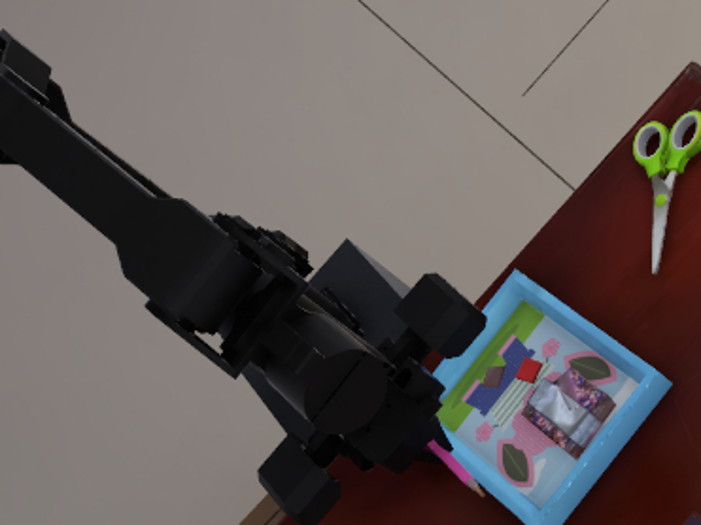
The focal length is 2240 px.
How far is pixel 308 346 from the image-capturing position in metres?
1.355

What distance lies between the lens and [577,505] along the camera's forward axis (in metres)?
1.522

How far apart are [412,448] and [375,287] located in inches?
14.04

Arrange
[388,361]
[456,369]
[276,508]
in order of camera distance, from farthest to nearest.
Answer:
[276,508] → [456,369] → [388,361]

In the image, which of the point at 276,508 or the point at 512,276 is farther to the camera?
the point at 276,508

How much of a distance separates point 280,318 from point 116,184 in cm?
13.8

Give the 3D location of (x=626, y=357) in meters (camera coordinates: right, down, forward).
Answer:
(0.189, 0.065, 1.536)

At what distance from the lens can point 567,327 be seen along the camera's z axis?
1601 mm

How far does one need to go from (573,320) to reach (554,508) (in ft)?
0.487

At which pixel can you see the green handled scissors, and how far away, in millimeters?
[675, 161], 1618 millimeters

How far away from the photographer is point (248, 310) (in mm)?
1404

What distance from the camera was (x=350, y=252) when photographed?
1.830m

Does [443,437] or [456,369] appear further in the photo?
[456,369]

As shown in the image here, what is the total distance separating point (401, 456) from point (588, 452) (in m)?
0.148

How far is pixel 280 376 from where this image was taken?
1.386 m

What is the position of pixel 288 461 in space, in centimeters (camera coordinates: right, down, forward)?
(-4.2, 13.4, 150.9)

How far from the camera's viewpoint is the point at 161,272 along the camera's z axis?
1.392m

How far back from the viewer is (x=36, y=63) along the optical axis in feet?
4.990
